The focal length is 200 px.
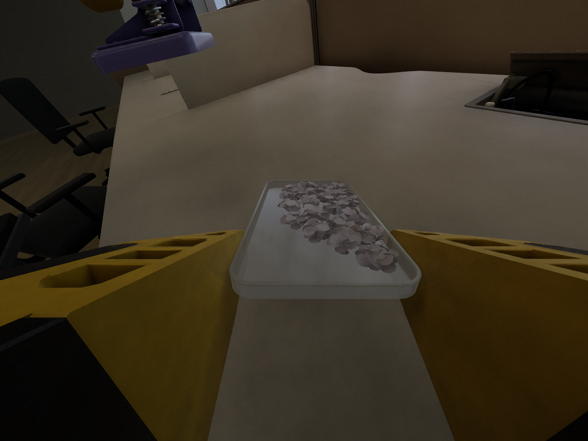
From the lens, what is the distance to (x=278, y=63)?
792mm

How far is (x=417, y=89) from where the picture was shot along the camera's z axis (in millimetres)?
467

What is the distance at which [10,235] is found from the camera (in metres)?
0.29

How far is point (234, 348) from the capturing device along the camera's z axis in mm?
155

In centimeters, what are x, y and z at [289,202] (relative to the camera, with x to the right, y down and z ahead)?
(-0.3, -1.0, 11.0)

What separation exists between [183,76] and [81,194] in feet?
3.60

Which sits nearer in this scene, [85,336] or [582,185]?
[85,336]

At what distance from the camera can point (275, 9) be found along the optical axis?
69.9 centimetres

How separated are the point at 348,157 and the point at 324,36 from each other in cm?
78.7

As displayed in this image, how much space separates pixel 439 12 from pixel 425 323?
752 mm

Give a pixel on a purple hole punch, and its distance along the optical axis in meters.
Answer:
[180, 27], 0.114 meters

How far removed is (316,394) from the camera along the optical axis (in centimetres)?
12.8

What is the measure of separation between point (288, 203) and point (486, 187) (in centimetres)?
24.5

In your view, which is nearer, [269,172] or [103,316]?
[103,316]

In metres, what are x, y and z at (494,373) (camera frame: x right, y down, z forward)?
(0.040, 0.031, 0.041)

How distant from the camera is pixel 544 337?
0.03 metres

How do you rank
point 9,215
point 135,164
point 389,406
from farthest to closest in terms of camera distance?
point 135,164 → point 9,215 → point 389,406

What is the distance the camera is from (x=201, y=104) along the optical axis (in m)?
0.73
